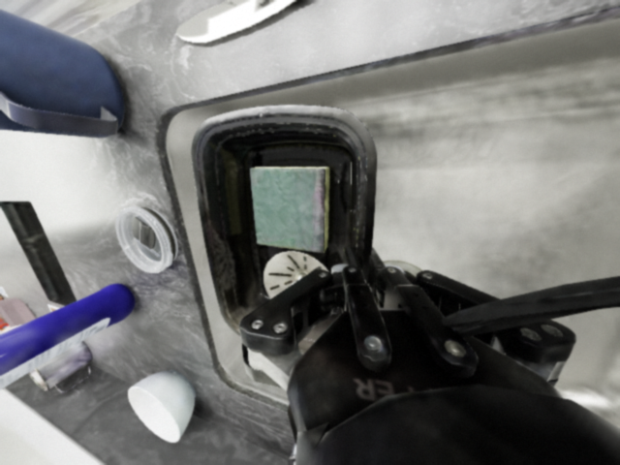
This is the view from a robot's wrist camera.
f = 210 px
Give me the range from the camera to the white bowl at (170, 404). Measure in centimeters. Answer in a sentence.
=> Along the camera's viewing axis, the white bowl at (170, 404) is 31.7 cm out.
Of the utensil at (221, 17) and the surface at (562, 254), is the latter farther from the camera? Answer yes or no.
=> Yes
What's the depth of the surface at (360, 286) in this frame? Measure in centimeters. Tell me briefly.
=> The surface at (360, 286) is at a depth of 10.0 cm.
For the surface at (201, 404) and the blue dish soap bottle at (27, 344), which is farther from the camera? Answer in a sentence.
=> Looking at the surface at (201, 404) and the blue dish soap bottle at (27, 344), the one further back is the surface at (201, 404).
